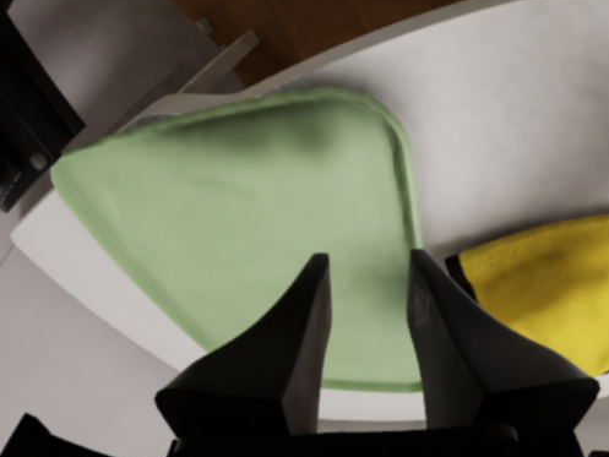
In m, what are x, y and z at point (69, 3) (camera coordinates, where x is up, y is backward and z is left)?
(0.471, -0.574, 0.527)

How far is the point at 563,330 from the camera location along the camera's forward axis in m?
0.235

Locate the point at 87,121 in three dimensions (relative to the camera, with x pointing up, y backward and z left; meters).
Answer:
(0.184, -0.560, 0.394)

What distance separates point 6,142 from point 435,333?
0.227 metres

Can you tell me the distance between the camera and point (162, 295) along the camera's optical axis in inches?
13.89

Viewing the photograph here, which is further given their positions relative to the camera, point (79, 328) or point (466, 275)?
point (79, 328)

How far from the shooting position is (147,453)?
503 mm

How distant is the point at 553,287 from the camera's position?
19.7 centimetres

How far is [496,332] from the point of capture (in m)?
0.063

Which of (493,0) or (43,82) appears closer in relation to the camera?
(493,0)

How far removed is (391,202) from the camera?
194 mm

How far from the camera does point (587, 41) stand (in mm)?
103

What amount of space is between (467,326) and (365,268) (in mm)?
176

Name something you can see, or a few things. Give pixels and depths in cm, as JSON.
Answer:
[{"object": "yellow towel", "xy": [608, 309], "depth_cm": 20.8}]

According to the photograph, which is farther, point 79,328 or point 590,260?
point 79,328

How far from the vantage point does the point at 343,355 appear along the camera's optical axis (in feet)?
1.195

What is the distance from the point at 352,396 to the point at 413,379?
0.131 metres

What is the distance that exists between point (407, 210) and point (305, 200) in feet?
0.189
